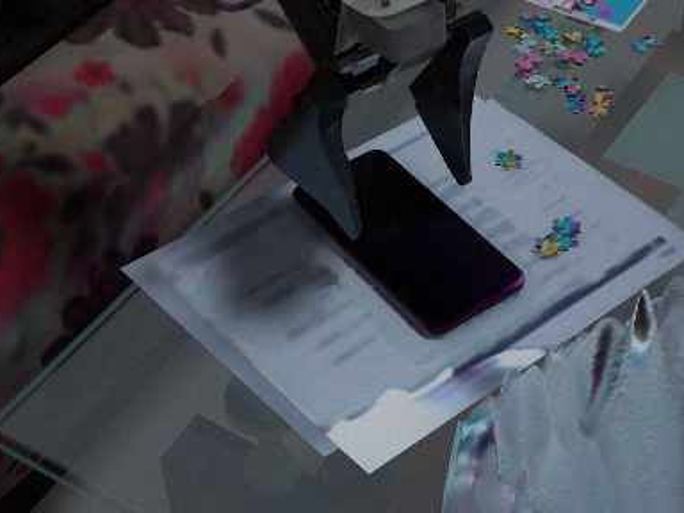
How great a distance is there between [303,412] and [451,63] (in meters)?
0.248

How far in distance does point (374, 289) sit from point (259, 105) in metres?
0.345

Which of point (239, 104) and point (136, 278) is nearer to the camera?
point (136, 278)

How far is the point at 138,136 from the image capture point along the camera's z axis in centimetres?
114.2

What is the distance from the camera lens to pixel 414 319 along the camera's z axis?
3.002 feet

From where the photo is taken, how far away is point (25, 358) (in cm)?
107.1

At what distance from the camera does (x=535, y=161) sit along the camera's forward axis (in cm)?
102.6

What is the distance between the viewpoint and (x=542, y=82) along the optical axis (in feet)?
3.580

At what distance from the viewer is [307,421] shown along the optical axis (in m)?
0.863

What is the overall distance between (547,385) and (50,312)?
0.414 meters

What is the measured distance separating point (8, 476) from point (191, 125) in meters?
0.330

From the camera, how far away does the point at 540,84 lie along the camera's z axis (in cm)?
109.0

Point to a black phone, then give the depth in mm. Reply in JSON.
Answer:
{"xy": [403, 227], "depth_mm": 966}

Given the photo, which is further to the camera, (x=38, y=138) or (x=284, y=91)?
(x=284, y=91)

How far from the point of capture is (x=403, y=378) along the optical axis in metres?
0.883

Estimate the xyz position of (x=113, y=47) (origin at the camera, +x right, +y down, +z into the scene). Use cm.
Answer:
(-19.2, -17.6, 118.9)

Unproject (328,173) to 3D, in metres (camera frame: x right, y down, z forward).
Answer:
(-0.009, -0.053, 0.898)

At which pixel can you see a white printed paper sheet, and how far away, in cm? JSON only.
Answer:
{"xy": [269, 282], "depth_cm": 94.7}

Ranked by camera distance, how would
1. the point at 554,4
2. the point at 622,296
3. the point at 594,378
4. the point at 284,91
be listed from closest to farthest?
the point at 594,378 < the point at 622,296 < the point at 554,4 < the point at 284,91
